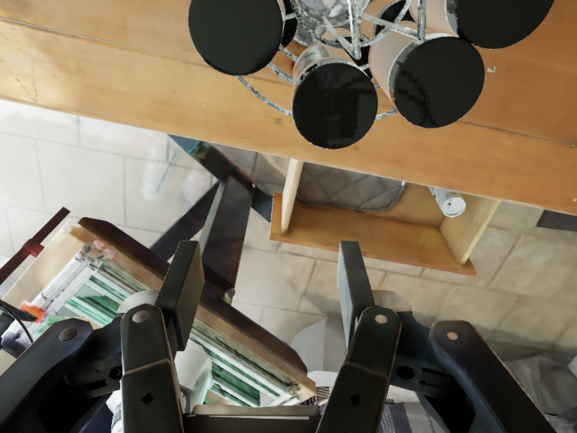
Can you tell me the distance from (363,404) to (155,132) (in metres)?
1.400

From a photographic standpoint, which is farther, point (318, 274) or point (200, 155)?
point (318, 274)

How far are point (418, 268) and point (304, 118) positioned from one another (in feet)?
5.142

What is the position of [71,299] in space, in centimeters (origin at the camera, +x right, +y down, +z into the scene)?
(-37.1, 14.2, 66.5)

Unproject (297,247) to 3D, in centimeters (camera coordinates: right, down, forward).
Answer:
(3.6, 12.8, 160.1)

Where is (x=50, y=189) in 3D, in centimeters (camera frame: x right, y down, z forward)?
(-90.5, -10.2, 148.0)

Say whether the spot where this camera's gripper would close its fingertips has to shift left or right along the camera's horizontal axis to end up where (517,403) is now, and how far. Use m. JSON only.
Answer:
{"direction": "right", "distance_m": 0.060}

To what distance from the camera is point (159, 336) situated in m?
0.106

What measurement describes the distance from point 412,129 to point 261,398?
61.8cm

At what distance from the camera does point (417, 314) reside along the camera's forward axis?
5.852 feet

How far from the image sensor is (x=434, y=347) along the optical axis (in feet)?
0.345

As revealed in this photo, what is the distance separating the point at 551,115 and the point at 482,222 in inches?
10.45

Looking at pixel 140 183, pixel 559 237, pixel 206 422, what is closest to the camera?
pixel 206 422

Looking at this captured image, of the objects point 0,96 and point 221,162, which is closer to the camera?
point 0,96

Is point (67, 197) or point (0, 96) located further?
point (67, 197)

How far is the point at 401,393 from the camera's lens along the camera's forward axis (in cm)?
157.3

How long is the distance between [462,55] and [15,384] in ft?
0.685

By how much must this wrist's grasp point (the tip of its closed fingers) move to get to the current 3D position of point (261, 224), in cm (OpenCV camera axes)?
(-9.9, 1.6, 138.5)

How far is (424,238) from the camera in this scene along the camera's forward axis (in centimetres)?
76.5

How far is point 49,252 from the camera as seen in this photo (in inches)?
25.60

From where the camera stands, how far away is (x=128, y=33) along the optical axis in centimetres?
39.6

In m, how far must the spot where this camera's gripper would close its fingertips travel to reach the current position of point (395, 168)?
0.344

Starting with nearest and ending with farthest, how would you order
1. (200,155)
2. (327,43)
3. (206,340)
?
(327,43) → (206,340) → (200,155)

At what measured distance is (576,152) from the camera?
453mm

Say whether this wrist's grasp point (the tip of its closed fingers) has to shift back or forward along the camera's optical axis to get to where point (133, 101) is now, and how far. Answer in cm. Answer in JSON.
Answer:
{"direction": "forward", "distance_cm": 27.2}

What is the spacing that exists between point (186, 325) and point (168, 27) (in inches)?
14.01

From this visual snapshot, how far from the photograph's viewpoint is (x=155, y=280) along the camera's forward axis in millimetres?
704
